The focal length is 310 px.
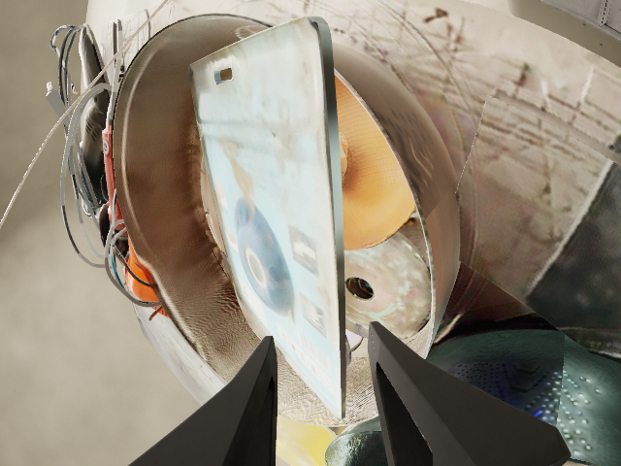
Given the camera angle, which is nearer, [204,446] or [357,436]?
[204,446]

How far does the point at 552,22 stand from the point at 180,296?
718mm

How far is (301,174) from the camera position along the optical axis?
0.108 m

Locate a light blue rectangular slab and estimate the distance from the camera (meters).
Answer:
[274,77], 0.100 meters

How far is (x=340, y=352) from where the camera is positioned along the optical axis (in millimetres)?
130

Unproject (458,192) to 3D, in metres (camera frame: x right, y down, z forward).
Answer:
(0.075, -0.020, 0.145)

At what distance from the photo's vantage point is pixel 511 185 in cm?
12.5

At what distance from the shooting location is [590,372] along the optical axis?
0.105 meters

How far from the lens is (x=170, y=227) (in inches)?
12.20

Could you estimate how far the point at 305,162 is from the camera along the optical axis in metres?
0.103

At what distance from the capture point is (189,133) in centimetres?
28.6

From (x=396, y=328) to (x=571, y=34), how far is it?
607 mm

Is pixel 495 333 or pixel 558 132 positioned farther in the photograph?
pixel 495 333

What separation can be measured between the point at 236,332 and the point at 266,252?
0.607 feet

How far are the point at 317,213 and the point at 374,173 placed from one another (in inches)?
2.70

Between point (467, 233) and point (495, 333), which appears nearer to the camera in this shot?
point (467, 233)

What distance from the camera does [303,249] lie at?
12.8cm

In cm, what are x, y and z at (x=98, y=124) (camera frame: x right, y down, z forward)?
(-30.6, -15.6, 35.9)
